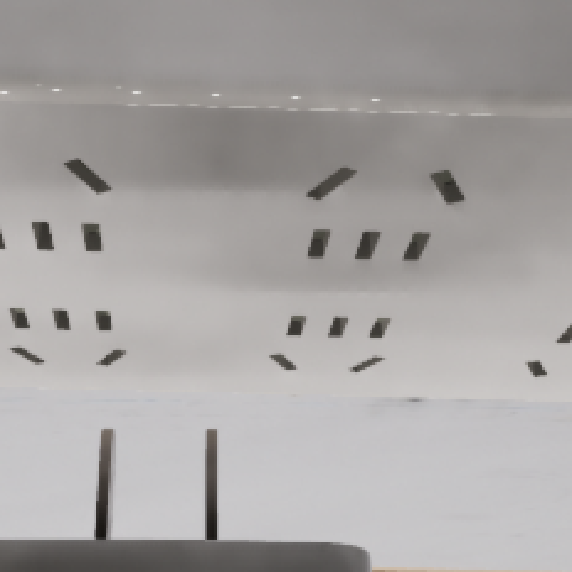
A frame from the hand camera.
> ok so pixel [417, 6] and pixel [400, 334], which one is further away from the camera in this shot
pixel [400, 334]
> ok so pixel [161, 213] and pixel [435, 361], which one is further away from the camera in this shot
pixel [435, 361]
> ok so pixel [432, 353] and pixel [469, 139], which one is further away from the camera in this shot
pixel [432, 353]
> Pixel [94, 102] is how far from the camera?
around 0.097m
